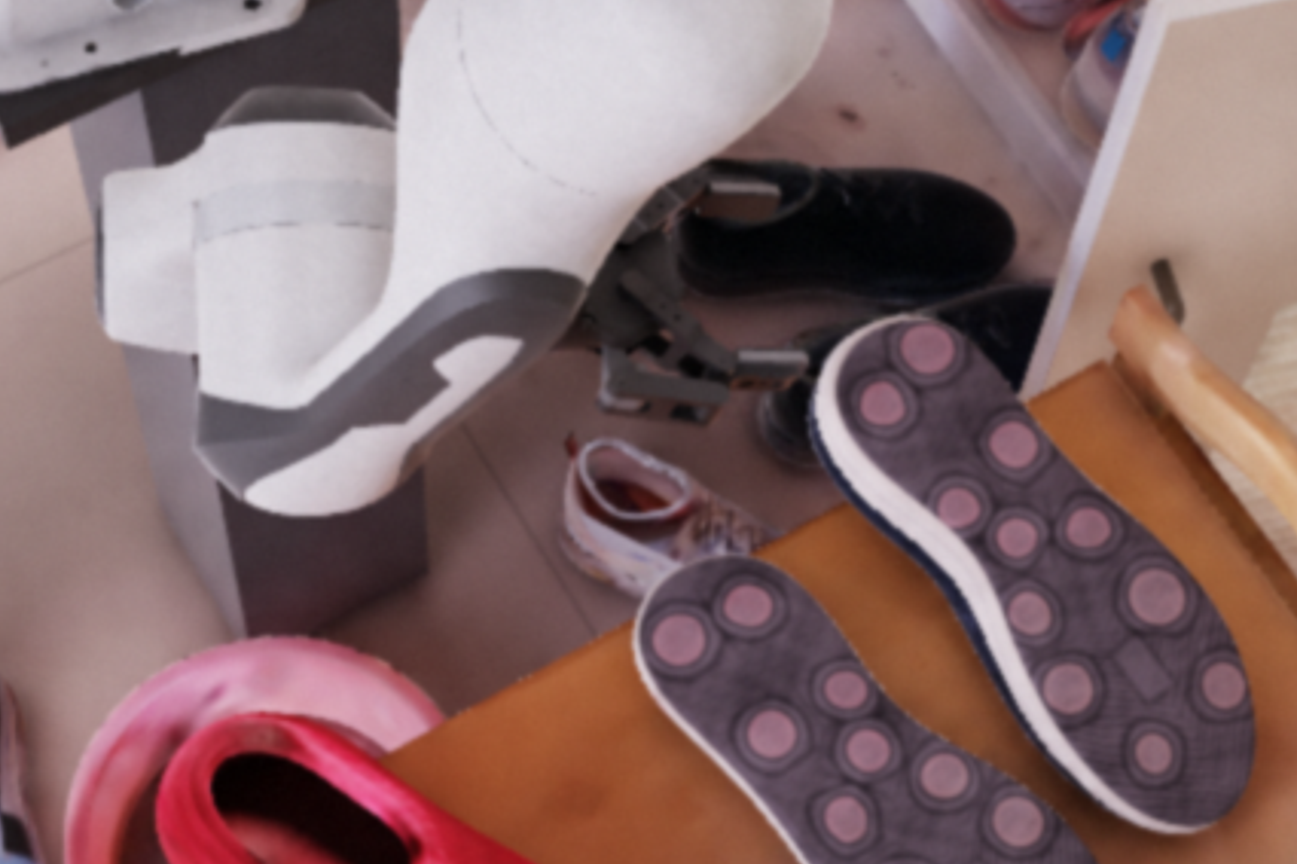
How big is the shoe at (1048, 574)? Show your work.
Actual size ≈ 25.5 cm
Edges: (862, 330), (1229, 812)
Apparent size = √((1229 - 862)² + (812 - 330)²) = 606 px
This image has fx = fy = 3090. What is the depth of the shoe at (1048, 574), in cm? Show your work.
Distance = focal length · actual size / apparent size = 3090 · 25.5 / 606 = 130.0 cm
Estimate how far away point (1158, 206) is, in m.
1.41
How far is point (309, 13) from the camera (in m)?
1.50
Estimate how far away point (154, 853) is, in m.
2.05
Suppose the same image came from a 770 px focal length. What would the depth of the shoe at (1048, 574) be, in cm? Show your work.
Distance = focal length · actual size / apparent size = 770 · 25.5 / 606 = 32.4 cm
